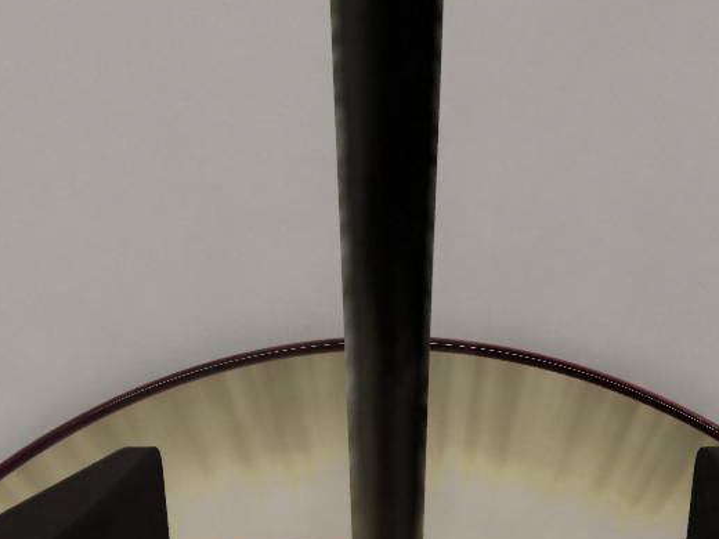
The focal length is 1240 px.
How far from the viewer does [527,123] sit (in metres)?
0.23

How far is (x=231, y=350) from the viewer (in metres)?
0.22

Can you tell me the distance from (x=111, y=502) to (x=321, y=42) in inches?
6.60

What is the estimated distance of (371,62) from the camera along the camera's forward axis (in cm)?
10.8

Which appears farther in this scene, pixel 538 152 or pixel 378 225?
pixel 538 152

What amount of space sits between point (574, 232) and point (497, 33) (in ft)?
0.14

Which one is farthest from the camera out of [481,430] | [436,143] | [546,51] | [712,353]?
[546,51]

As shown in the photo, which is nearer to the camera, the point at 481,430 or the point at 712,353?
the point at 481,430

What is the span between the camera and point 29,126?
23.3cm

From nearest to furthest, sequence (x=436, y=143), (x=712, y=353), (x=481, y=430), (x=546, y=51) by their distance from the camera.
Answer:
(x=436, y=143), (x=481, y=430), (x=712, y=353), (x=546, y=51)

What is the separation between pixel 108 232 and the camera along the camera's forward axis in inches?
8.85

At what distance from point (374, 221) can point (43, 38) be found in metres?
0.14

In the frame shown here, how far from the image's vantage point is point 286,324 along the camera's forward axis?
217 mm

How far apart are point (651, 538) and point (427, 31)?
4.08 inches

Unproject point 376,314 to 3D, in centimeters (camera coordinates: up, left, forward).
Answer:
(-0.4, -0.2, 11.7)

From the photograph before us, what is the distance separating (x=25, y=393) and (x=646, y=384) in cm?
10.6

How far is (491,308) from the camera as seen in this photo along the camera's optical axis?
0.22 metres

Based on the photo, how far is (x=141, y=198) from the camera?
22.7 cm

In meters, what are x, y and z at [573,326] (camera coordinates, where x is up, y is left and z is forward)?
(-0.010, -0.037, 0.215)

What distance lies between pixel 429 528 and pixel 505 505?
12 millimetres

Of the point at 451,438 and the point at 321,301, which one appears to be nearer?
the point at 451,438

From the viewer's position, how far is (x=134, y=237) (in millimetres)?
224

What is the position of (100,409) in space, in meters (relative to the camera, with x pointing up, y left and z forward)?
(-0.020, 0.037, 0.180)
